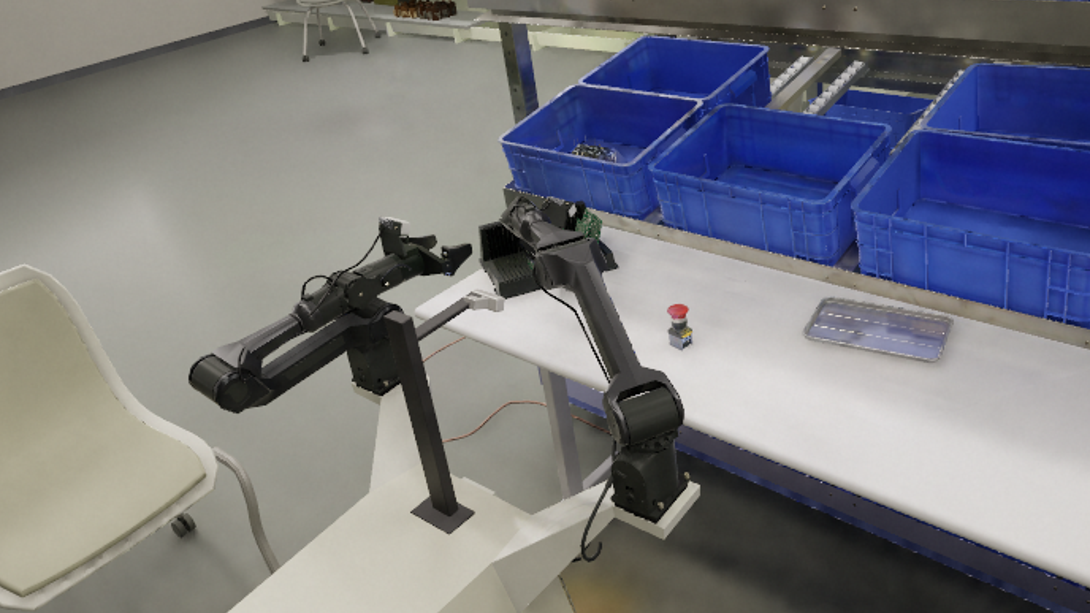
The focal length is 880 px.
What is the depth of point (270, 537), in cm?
232.2
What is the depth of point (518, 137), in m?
2.243
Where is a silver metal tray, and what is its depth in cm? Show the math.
Position in the image: (883, 322)
Opposite edges: (811, 317), (947, 340)
Apparent size = √((947 - 811)² + (340 - 317)²) = 138 px
Actual size ≈ 23.6 cm
Depth = focal length × actual size / apparent size = 880 × 23.6 / 138 = 150.5 cm
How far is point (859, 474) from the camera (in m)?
1.255
